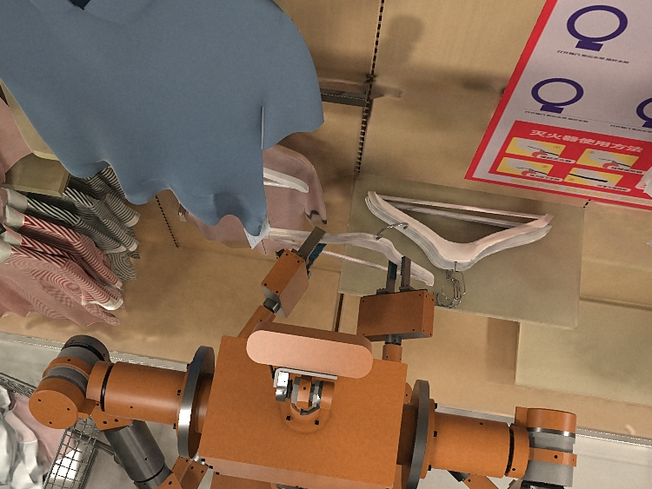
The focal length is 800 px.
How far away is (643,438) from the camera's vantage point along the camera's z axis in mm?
2552

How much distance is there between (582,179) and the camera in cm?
188.2

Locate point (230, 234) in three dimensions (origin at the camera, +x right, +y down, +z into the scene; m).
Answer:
(-0.272, -0.030, 2.271)

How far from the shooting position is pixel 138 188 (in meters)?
1.34

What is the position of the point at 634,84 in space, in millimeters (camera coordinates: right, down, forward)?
(585, -304, 1513)

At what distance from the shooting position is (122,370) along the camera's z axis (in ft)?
3.87

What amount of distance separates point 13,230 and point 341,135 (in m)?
0.81

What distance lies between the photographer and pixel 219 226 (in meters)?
2.25

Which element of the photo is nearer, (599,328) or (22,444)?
(22,444)

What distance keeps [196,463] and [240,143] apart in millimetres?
643

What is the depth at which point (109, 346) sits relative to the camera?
2624 millimetres

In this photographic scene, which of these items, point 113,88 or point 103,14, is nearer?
point 103,14

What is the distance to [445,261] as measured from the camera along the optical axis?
1.90m

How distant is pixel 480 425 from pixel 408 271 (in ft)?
1.81

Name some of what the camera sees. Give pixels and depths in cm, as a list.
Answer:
- hanger (383, 245): 160.6 cm
- red striped shirts (20, 274): 204.1 cm

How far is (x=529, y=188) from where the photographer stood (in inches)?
77.50

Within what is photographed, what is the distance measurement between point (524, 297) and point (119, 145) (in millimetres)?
1104

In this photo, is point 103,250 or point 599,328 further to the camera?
point 599,328
